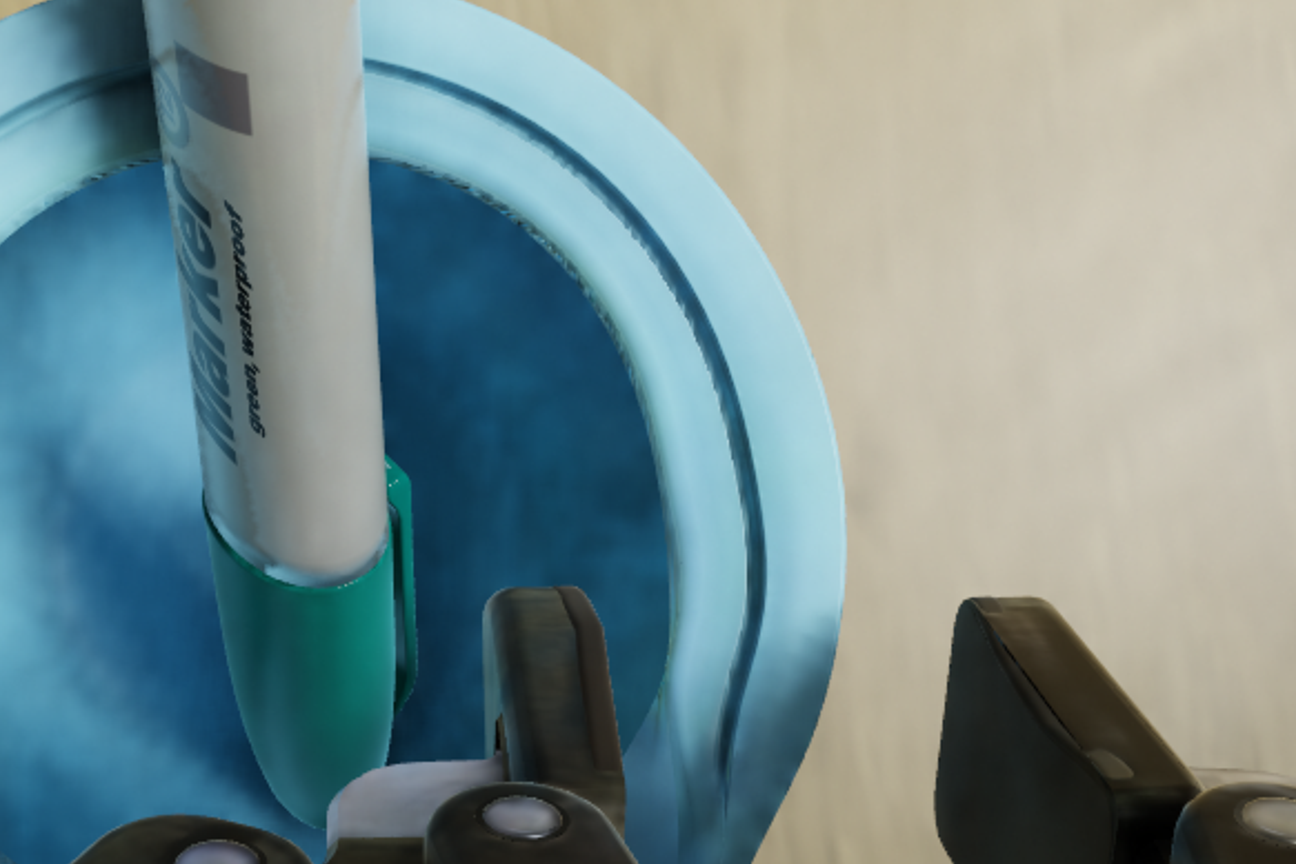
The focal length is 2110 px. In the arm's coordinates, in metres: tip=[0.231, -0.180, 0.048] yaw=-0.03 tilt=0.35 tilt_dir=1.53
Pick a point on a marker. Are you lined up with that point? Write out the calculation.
Marker: pixel (263, 187)
Spot straight below the gripper: (731, 693)
Offset right in the image ~ -0.040 m
Offset up in the image ~ 0.040 m
Image right, in the arm's axes = (cos(yaw), sin(yaw)) = (cos(-0.03), sin(-0.03)) = (1.000, -0.030)
Image up, in the arm's axes = (-sin(yaw), cos(yaw)) = (0.030, 1.000)
Move = offset right * image right + offset up * image up = -0.040 * (1.000, -0.030) + 0.040 * (0.030, 1.000) = (-0.039, 0.041) m
New position = tip + move = (0.231, -0.180) + (-0.039, 0.041) = (0.192, -0.139) m
Distance to move = sqrt((-0.039)**2 + 0.041**2) = 0.057 m
Lined up (within 0.02 m)? 0.057 >= 0.02, so no
